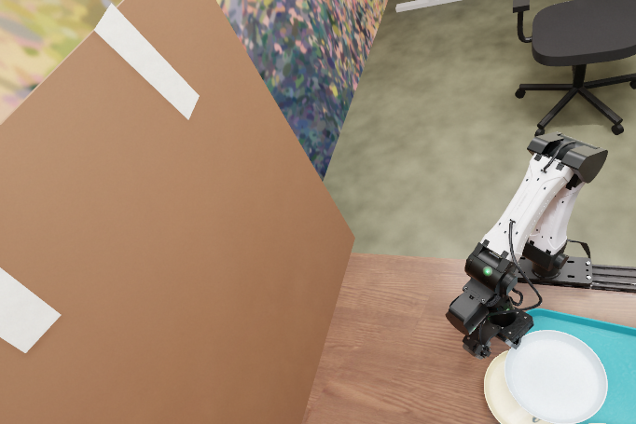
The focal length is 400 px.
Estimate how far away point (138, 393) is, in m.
0.568
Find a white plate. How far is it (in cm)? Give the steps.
Position in the image: (545, 386)
Edges: (524, 408), (587, 345)
Apparent size = sqrt((587 - 524)^2 + (408 - 345)^2) = 89 px
Actual size: about 18.2 cm
Distance from the camera = focal length * actual size / apparent size = 400 * 18.2 / 89 = 81.8 cm
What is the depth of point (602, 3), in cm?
194.7
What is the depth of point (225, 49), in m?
0.709
